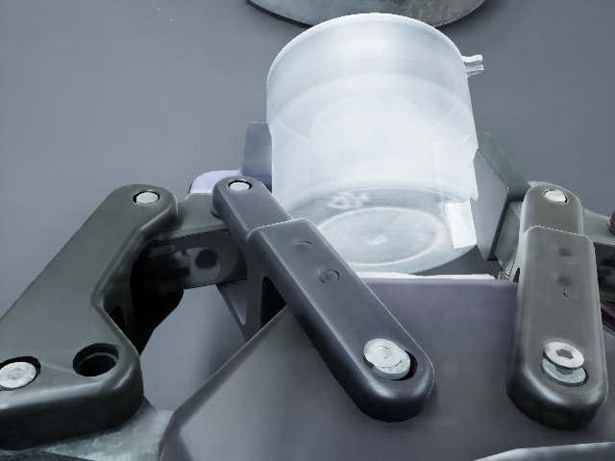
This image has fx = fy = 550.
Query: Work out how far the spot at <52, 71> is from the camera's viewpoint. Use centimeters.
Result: 20.8 centimeters
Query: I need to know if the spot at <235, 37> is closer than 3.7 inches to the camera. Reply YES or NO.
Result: NO
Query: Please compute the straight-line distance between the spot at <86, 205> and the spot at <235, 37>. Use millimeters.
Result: 91 millimeters
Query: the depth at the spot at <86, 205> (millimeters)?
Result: 184 millimeters
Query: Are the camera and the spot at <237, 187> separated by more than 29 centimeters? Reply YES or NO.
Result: NO
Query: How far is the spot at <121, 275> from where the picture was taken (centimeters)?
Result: 9.5 centimeters
